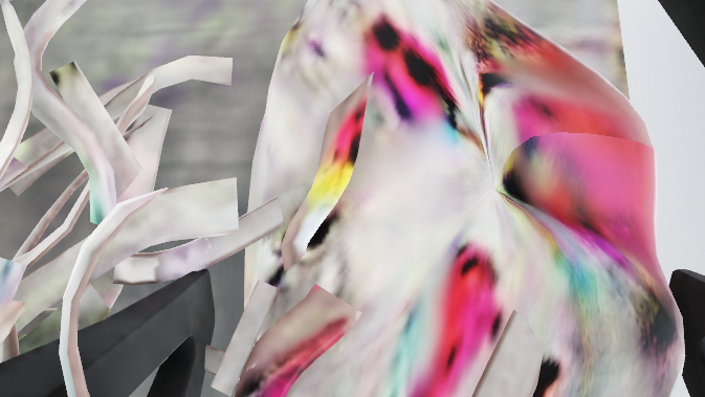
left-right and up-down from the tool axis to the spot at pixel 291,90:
3.2 centimeters to the left; 4.0 centimeters up
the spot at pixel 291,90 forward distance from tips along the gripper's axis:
1.9 centimeters
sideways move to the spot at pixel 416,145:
0.5 centimeters to the left
